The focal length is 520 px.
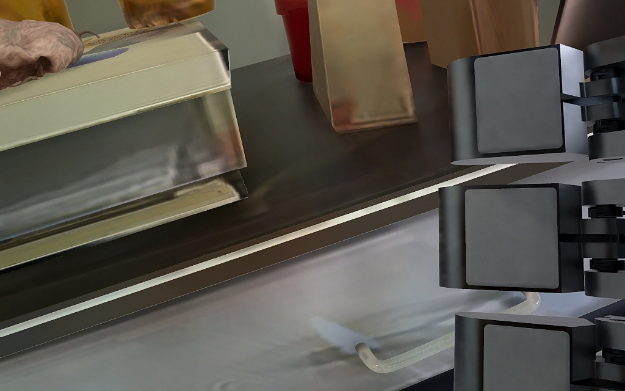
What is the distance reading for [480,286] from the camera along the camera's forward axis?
0.14 metres

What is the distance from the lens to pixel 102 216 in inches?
10.03

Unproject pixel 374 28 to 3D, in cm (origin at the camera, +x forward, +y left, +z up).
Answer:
(29.4, -3.5, 9.4)

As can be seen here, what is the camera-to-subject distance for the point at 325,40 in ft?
1.00

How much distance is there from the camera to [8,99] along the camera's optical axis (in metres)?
0.24

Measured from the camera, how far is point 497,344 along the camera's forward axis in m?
0.13

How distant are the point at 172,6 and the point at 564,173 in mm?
294

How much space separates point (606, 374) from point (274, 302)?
15.5 cm

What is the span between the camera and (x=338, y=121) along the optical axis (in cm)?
32.3

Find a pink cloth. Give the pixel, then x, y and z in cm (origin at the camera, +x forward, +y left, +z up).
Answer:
[25,39], at (28.7, 15.7, 8.5)

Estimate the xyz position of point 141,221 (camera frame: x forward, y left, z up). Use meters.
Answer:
(0.240, 0.078, -0.012)

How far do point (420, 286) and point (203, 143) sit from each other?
136 millimetres

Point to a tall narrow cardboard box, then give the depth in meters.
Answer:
[348,84], 0.312 meters

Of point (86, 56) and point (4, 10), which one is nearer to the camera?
point (86, 56)

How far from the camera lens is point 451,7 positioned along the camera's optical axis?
34.8 centimetres

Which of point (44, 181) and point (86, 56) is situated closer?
point (44, 181)

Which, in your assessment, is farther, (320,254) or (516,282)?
(320,254)

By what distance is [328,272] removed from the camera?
10.17 inches

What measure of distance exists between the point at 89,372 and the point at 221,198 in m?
0.10
